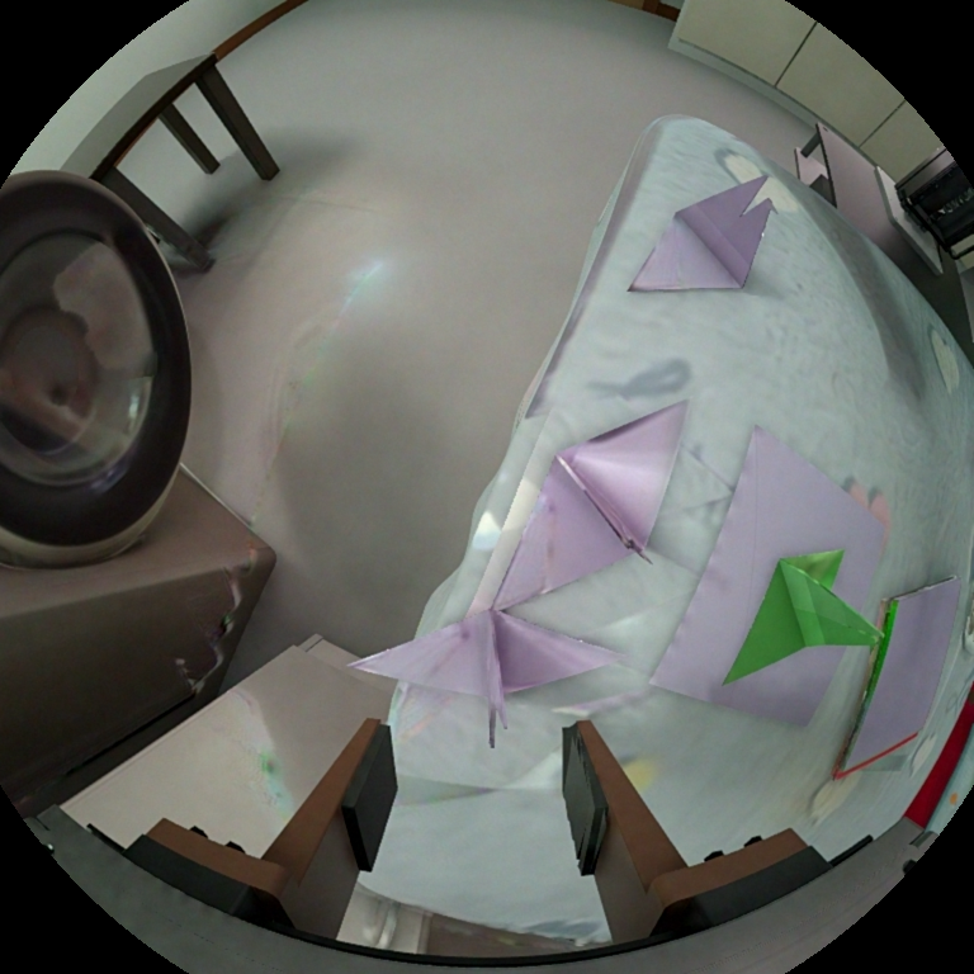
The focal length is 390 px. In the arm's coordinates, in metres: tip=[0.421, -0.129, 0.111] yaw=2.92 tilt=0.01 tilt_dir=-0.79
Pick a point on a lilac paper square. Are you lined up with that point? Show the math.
Lilac paper square: pixel (802, 524)
Spot straight below the gripper: (483, 658)
Error right in the image ≈ 0.183 m
Error up in the image ≈ 0.061 m
Image right, in the arm's axes = (cos(yaw), sin(yaw)) = (cos(2.92), sin(2.92)) = (-0.976, 0.220)
Image up, in the arm's axes = (-sin(yaw), cos(yaw)) = (-0.220, -0.976)
Move = error right · image right + error up · image up = 0.183 · (-0.976, 0.220) + 0.061 · (-0.220, -0.976) = (-0.192, -0.019) m
Target = tip + move = (0.421, -0.129) + (-0.192, -0.019) = (0.229, -0.148) m
Length of the move = √((-0.192)² + (-0.019)²) = 0.193 m
Lined up (within 0.02 m)? 0.193 ≥ 0.02, so no
